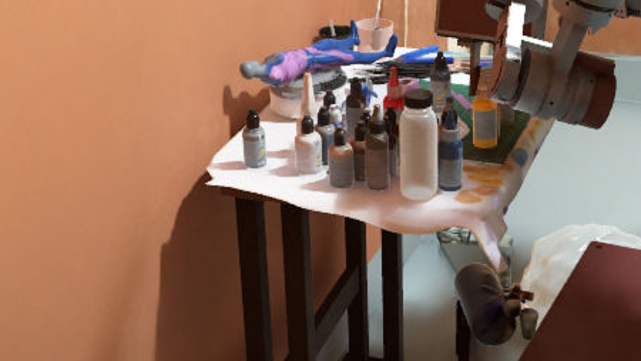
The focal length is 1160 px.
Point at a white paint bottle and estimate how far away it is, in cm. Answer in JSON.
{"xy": [304, 159], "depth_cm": 167.9}
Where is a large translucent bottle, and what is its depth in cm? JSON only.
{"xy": [412, 170], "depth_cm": 157.5}
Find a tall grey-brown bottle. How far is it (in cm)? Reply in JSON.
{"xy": [379, 156], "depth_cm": 160.7}
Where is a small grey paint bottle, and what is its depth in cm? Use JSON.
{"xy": [254, 153], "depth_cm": 171.0}
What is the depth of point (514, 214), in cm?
303.3
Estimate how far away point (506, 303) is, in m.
2.255
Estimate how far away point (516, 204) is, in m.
3.085
